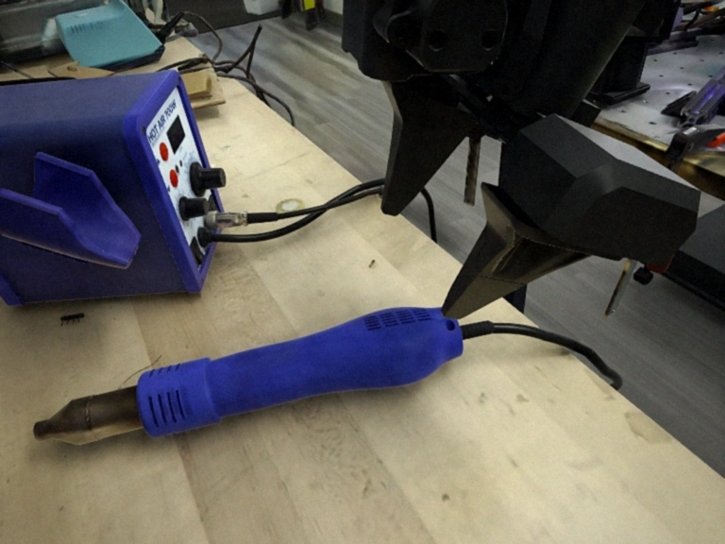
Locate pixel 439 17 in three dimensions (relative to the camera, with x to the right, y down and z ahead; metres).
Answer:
(0.023, -0.076, 0.153)

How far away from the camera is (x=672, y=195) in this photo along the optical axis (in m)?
0.159

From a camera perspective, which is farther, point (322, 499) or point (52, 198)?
point (52, 198)

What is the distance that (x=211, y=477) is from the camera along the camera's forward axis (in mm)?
270

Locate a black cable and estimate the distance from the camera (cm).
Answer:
(589,354), 31.6 cm

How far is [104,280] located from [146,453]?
0.477ft

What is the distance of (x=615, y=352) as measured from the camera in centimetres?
147.4

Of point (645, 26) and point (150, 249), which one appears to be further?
point (150, 249)

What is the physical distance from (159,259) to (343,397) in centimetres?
16.6

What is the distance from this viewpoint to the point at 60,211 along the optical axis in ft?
0.874

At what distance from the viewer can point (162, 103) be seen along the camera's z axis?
0.335 meters

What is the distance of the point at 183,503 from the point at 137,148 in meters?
0.201

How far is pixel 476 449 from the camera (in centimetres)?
27.0

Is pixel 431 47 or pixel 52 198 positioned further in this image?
pixel 52 198

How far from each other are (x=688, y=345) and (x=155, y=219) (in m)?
1.589

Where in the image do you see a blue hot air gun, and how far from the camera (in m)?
(230, 390), 0.275 m

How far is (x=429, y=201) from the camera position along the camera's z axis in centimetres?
54.8

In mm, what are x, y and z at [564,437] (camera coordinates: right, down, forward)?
(108, 88, 271)

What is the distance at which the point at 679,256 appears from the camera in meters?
1.540
